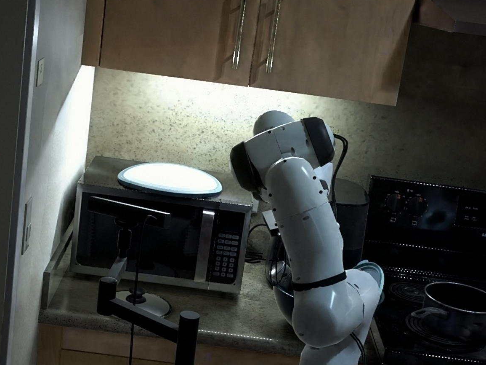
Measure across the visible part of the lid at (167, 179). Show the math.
Physical span ≈ 29.3 cm
Edge pixels: (119, 173), (221, 186)
Apparent span = √((221 - 119)² + (186 - 173)²) = 103 px
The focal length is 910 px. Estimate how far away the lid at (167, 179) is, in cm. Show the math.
Distance from the camera = focal length · physical span / apparent span = 910 · 29.3 / 103 = 258.9 cm
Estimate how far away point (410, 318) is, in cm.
246.3
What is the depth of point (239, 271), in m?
2.511
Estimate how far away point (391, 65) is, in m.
2.450
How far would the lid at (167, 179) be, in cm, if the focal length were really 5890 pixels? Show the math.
Distance from the camera = focal length · physical span / apparent span = 5890 · 29.3 / 103 = 1675.5 cm
